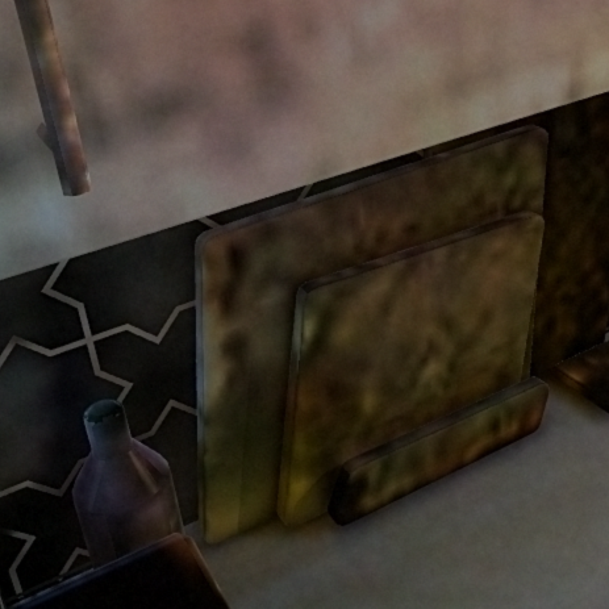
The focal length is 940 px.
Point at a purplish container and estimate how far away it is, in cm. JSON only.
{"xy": [113, 516], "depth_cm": 69.7}
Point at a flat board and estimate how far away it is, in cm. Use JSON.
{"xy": [604, 378], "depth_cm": 97.9}
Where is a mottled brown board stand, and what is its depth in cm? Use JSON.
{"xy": [508, 425], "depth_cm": 90.6}
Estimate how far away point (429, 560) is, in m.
0.79
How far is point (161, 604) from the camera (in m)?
0.38
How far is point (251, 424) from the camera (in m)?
0.81
